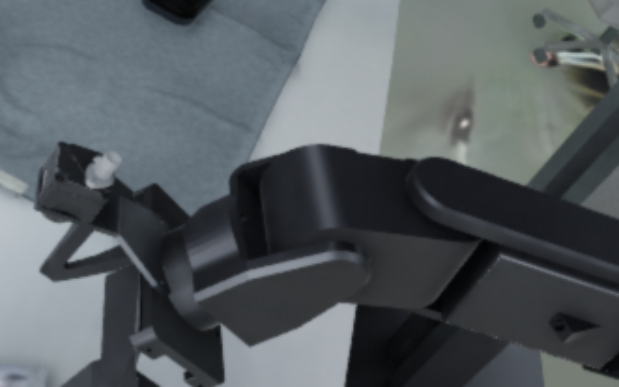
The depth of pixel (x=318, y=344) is 58 cm.
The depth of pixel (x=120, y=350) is 33 cm.
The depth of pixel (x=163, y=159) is 65 cm.
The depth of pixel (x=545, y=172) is 99 cm.
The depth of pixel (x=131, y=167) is 63 cm.
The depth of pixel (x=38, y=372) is 45 cm.
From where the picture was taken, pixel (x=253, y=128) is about 73 cm away.
